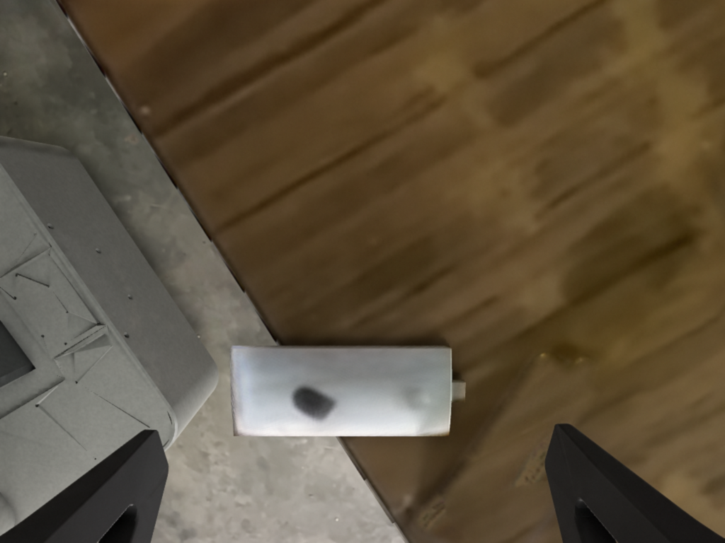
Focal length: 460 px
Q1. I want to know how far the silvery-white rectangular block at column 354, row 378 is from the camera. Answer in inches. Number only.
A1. 5.1

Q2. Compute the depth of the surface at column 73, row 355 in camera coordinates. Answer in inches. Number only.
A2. 24.3

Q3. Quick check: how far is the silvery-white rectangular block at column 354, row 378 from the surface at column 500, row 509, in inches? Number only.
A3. 2.5

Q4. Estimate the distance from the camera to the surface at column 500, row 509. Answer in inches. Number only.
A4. 5.6

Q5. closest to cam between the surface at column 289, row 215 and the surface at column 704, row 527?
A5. surface at column 704, row 527

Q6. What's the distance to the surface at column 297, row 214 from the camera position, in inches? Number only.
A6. 5.1

